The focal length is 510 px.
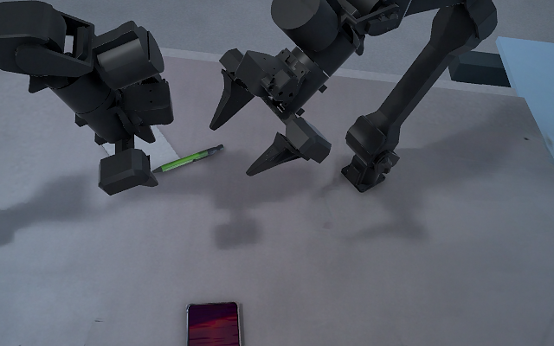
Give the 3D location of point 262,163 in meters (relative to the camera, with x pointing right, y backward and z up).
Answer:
(-0.018, -0.627, 0.012)

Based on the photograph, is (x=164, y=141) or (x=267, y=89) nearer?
(x=267, y=89)

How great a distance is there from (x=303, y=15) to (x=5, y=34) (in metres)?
0.302

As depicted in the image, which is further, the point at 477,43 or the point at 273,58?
the point at 477,43

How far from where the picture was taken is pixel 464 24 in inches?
30.12

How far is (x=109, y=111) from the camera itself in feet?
2.060

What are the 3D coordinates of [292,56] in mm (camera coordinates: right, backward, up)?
(18, -618, 141)

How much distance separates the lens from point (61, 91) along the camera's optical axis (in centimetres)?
58.6

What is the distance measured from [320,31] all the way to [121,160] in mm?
289

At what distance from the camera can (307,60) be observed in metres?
0.609

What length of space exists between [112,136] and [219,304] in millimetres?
317

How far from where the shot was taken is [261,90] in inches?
22.67

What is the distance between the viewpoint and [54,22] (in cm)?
55.0

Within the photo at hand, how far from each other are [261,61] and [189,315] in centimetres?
41.9

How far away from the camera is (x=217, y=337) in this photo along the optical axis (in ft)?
2.529

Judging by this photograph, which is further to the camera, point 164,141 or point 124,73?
point 164,141

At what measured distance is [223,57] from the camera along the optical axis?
0.663m
